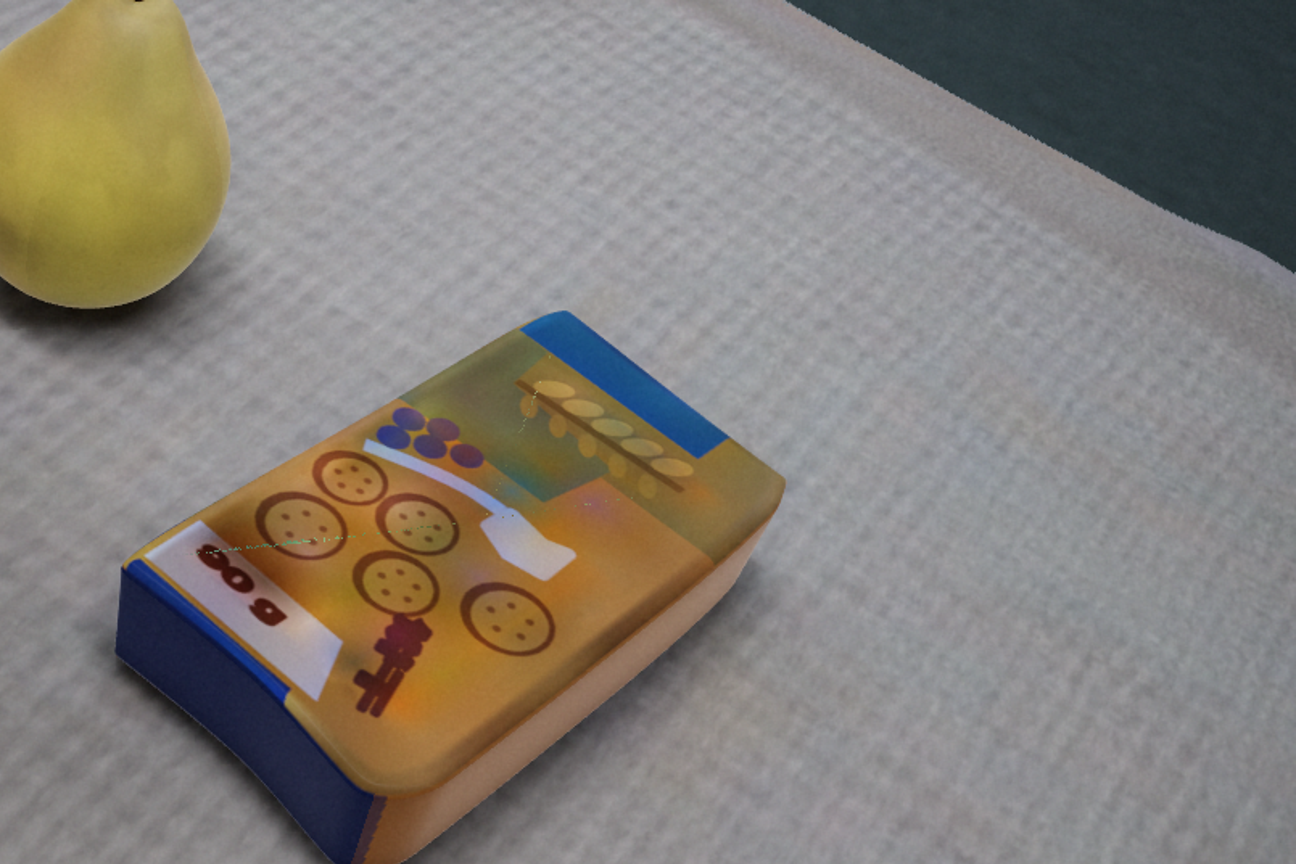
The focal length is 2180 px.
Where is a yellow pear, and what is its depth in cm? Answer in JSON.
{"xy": [139, 153], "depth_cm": 53.6}
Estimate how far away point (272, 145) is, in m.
0.649
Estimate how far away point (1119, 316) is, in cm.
70.4
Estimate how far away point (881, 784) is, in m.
0.534
